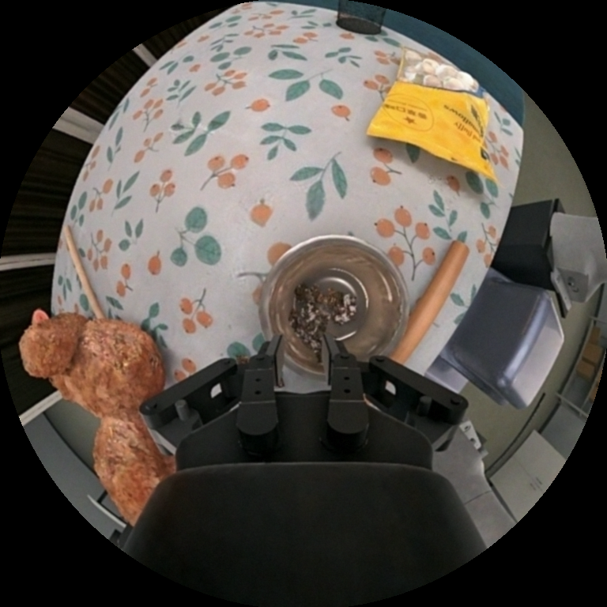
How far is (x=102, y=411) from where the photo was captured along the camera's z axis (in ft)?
0.477

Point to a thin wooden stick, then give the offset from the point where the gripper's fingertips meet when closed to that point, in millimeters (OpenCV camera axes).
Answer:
[79, 265], offset (-385, -99, 61)

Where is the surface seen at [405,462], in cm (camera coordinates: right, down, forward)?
(2.8, 4.4, 4.2)

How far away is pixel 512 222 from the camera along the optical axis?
0.944 feet

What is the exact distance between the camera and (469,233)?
0.199 metres

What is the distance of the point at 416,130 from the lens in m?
0.146

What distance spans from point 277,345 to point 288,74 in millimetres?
335

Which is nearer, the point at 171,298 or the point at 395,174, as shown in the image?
the point at 395,174

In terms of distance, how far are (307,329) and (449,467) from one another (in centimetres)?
29.1

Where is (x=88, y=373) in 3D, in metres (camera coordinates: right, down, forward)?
(-0.235, 0.076, 0.135)

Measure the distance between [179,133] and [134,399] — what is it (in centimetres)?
34.0

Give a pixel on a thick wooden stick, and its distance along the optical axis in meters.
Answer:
[426,303], 0.198 meters

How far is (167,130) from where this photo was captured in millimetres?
181

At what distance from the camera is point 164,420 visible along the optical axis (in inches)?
2.38

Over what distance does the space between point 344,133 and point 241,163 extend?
0.398 ft

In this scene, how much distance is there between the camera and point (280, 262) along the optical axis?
171 mm

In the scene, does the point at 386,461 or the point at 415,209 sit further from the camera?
the point at 415,209

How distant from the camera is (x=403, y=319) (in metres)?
0.178

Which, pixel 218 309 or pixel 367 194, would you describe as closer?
pixel 367 194
